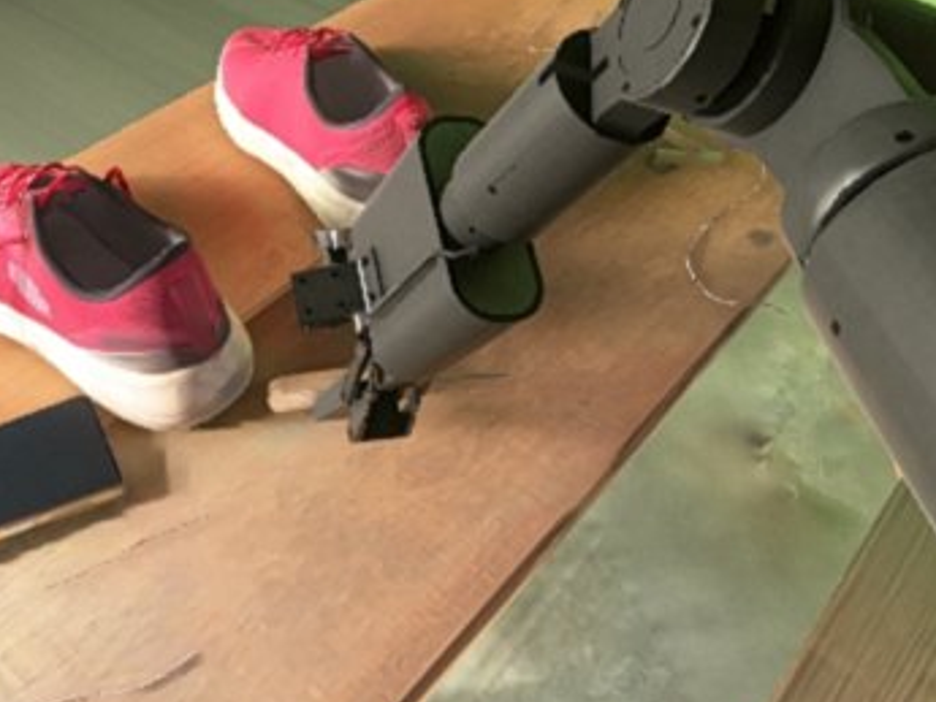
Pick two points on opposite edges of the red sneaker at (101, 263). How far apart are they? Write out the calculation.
Real size ≈ 11.6 cm
Edges: (42, 354), (140, 206)
Size in the image = √((140 − 42)² + (354 − 206)²) = 178 px
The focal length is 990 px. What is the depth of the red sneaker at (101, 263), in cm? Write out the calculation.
Depth = focal length × real size / size in the image = 990 × 11.6 / 178 = 64.5 cm
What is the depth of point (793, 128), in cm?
29.1
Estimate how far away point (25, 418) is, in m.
0.602
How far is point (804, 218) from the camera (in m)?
0.247
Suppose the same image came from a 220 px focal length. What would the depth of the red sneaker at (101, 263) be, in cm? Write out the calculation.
Depth = focal length × real size / size in the image = 220 × 11.6 / 178 = 14.3 cm
